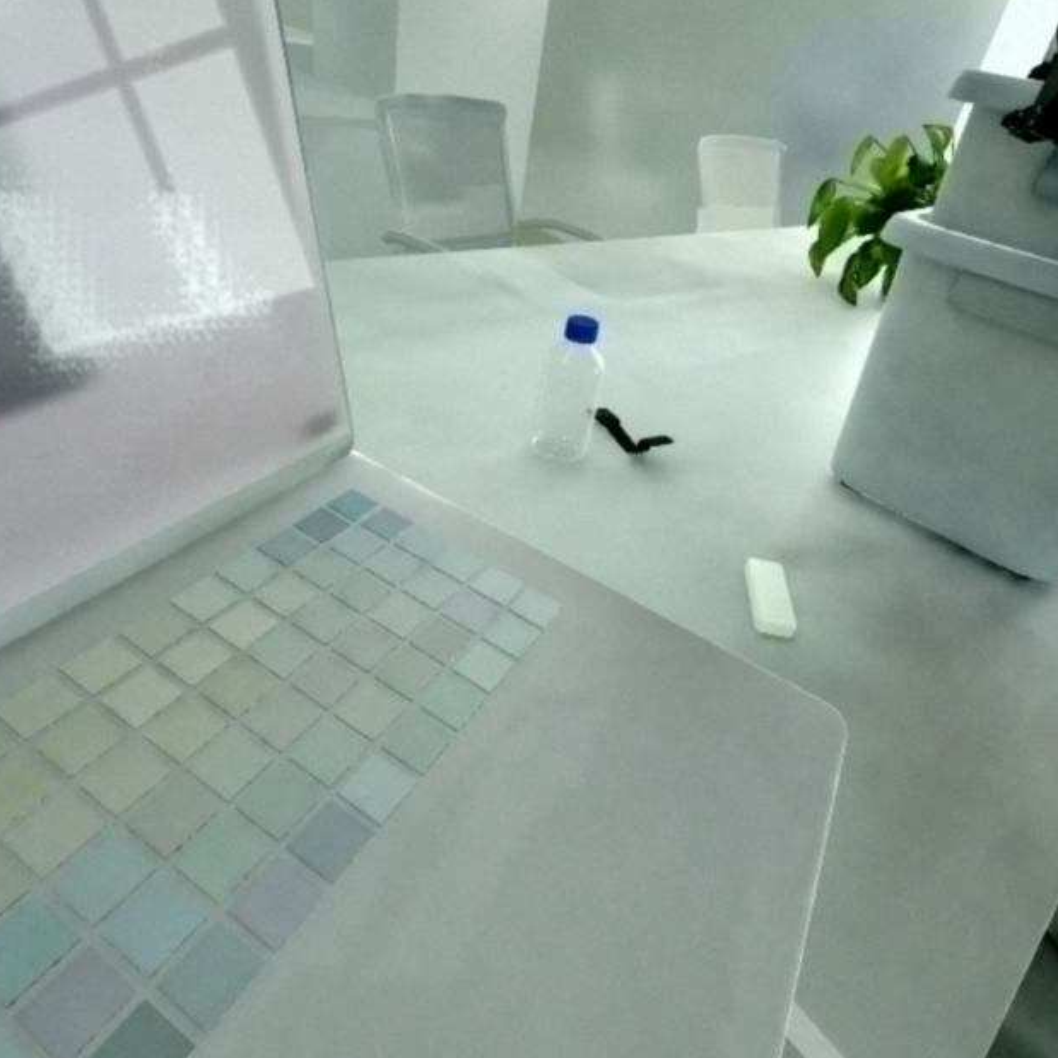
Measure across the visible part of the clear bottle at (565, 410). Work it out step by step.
Real size ≈ 11.9 cm
Edges: (557, 461), (578, 343)
Size in pixels = sqrt((578 - 557)^2 + (461 - 343)^2) = 120 px
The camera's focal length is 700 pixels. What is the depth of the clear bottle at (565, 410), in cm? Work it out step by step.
Distance from the camera = focal length * real size / size in pixels = 700 * 11.9 / 120 = 69.4 cm
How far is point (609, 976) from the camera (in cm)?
17.0
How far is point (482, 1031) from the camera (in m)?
0.156
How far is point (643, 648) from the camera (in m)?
0.261
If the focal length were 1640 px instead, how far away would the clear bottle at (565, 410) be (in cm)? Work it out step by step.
Distance from the camera = focal length * real size / size in pixels = 1640 * 11.9 / 120 = 162.6 cm
